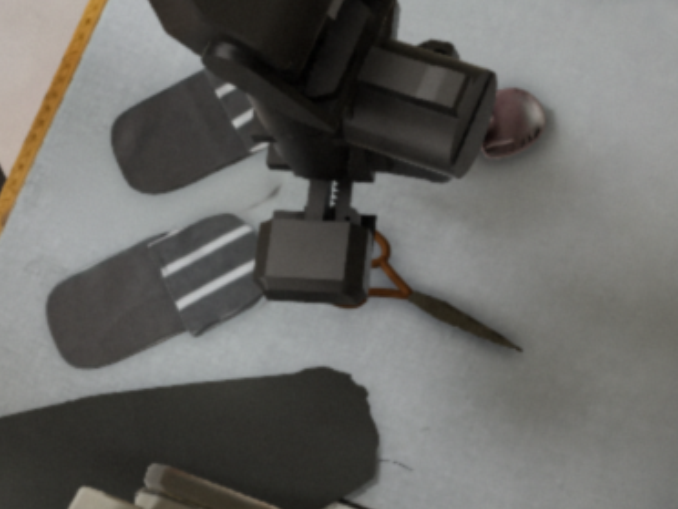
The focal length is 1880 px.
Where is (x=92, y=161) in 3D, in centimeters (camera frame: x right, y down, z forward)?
(-15.5, -5.9, 118.8)

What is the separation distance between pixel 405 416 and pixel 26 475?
23.1 centimetres

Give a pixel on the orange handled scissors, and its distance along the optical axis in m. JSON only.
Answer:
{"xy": [462, 320], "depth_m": 1.159}

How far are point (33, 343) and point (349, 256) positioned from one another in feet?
0.794

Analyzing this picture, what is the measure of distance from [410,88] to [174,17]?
4.70 inches

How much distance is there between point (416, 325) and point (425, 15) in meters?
0.205

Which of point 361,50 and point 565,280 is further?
point 565,280

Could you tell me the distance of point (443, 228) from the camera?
3.875ft

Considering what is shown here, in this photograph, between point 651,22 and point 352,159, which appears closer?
point 352,159

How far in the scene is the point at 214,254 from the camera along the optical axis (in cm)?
116.8

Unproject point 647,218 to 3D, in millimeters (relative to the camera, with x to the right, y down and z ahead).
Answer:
(195, -23, 1185)

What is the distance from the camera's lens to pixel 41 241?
3.853ft

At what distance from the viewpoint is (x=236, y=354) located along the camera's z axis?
115.9 cm

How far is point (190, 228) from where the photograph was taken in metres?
1.174

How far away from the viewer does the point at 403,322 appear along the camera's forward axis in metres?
1.166

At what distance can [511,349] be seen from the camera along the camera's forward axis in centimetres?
116.2

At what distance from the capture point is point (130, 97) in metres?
1.199
